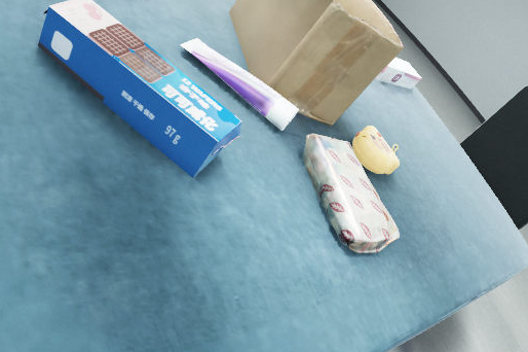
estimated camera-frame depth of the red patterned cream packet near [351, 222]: 0.457 metres
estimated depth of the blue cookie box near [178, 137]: 0.368 metres
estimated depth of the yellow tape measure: 0.600 metres
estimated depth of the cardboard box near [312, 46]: 0.502 metres
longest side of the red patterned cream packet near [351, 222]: 0.156 metres
